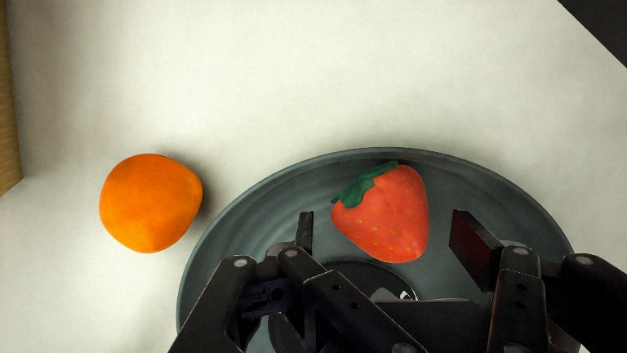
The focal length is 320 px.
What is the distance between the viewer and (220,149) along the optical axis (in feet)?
0.662

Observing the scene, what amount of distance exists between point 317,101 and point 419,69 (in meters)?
0.062

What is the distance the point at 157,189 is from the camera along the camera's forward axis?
6.70 inches

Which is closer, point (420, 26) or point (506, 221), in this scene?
point (420, 26)

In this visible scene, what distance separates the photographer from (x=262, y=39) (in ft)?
0.593

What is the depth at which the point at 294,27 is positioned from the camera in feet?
0.585

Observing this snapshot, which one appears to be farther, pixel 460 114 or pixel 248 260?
pixel 460 114

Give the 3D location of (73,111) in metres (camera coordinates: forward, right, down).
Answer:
(0.198, -0.149, -0.040)

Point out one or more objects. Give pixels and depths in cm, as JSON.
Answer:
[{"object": "orange fruit", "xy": [142, 203], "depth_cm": 16.6}, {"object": "toy strawberry", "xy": [376, 221], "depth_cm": 15.2}]

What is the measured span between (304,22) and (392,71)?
0.057m

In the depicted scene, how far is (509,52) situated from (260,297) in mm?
183

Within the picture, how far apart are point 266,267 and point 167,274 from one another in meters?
0.148

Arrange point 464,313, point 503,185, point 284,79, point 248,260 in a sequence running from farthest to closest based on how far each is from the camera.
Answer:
point 284,79 > point 503,185 > point 248,260 > point 464,313

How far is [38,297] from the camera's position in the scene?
24.3 cm

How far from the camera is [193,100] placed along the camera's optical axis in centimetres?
19.3

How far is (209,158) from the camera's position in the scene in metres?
0.204

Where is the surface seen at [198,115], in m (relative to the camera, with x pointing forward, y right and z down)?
(0.196, -0.071, -0.037)

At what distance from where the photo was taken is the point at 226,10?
0.177 m
